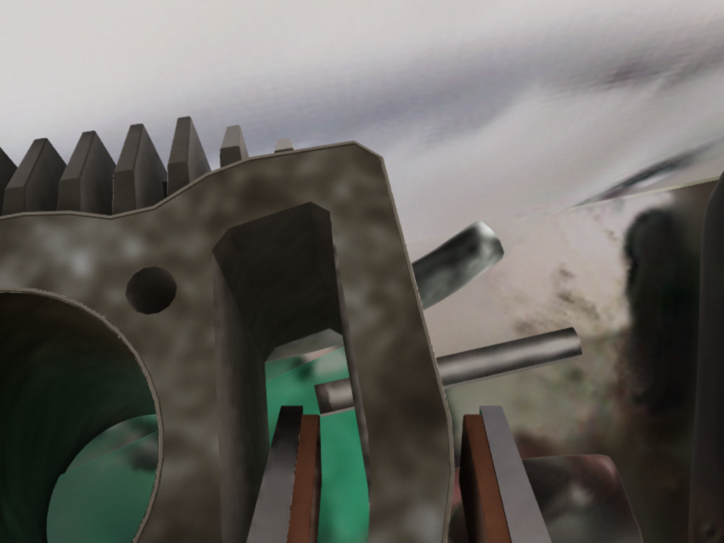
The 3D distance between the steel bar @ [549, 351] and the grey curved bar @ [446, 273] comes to 0.036 m.
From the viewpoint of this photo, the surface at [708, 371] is 0.203 m away.
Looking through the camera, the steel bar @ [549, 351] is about 0.218 m away.
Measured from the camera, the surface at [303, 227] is 0.141 m away.
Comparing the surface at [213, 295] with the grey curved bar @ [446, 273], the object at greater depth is the grey curved bar @ [446, 273].
